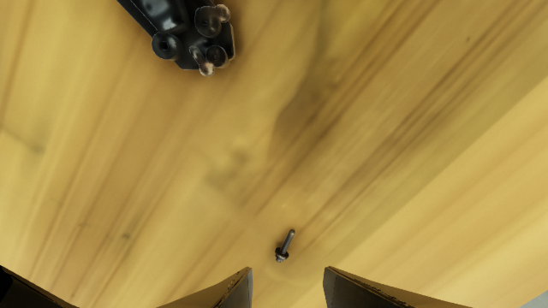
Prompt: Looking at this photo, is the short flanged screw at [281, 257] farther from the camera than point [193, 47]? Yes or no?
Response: Yes

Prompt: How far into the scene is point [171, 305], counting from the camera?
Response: Roughly 44mm

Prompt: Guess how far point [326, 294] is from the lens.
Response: Roughly 94mm

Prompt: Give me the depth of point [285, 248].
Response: Roughly 151mm

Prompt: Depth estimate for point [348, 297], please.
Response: Roughly 70mm

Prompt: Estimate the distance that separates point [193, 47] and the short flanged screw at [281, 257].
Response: Roughly 136mm

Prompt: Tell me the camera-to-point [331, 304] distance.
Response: Roughly 86mm

